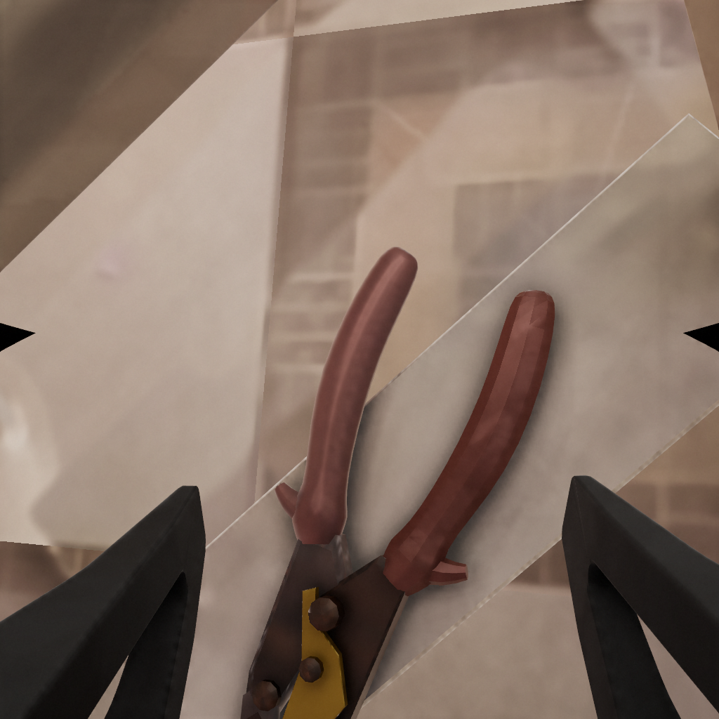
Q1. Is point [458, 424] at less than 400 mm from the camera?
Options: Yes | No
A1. Yes

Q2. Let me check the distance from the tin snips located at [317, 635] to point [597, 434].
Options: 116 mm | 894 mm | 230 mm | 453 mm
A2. 116 mm

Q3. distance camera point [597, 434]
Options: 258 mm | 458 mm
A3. 258 mm

